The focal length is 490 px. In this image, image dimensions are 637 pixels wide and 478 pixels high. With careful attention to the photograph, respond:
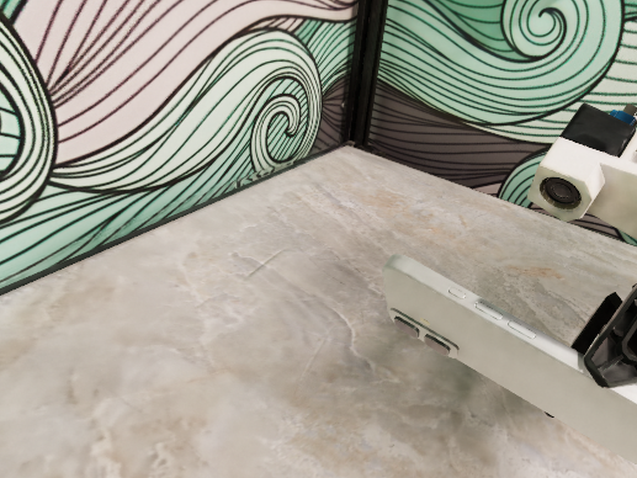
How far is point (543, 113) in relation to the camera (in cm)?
61.4

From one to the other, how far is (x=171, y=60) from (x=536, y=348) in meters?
0.41

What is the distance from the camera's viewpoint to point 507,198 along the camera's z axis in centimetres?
67.1

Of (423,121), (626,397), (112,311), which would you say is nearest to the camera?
(626,397)

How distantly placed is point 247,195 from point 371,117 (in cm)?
29.3

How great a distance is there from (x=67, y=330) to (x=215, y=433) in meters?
0.13

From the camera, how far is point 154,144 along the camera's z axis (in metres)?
0.49

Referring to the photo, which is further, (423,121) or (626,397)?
(423,121)

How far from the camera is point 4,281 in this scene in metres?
0.41

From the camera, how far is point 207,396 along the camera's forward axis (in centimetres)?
28.7

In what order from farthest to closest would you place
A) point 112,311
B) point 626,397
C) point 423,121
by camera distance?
1. point 423,121
2. point 112,311
3. point 626,397

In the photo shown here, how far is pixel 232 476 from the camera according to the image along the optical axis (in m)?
0.24

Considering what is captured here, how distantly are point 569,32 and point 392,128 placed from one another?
25.2 centimetres

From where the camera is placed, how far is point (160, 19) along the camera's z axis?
1.514 feet

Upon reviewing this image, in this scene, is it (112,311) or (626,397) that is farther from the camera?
(112,311)

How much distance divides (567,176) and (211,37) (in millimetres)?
379

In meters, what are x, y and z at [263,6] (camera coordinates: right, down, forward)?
(-0.045, -0.218, 0.552)

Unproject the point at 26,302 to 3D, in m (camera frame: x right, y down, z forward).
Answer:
(-0.183, 0.046, 0.351)

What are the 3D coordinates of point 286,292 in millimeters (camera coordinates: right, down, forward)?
(-21, 44, 385)

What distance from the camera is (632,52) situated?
0.55m

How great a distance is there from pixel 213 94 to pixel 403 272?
388mm

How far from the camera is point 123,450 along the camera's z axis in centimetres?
25.2
